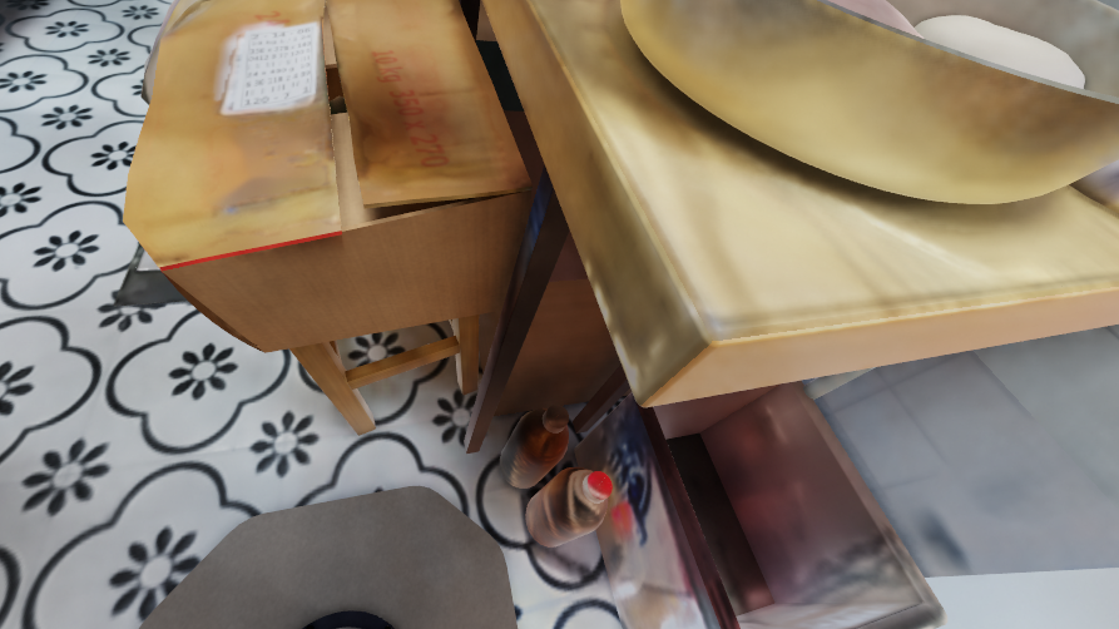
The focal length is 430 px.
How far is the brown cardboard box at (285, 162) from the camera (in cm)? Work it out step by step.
True size ≈ 28.8 cm
Edges: (126, 191), (507, 122)
Size in the image = sqrt((507 - 126)^2 + (191 - 122)^2) = 387 px
Distance = focal length * true size / size in the image = 430 * 28.8 / 387 = 32.0 cm
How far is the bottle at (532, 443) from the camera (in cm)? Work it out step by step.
True size ≈ 8.2 cm
Edges: (512, 432), (561, 459)
Size in the image = sqrt((561 - 512)^2 + (459 - 432)^2) = 56 px
Distance = focal length * true size / size in the image = 430 * 8.2 / 56 = 63.0 cm
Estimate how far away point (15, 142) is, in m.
1.027
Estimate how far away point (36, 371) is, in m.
0.735
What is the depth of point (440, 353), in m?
0.660
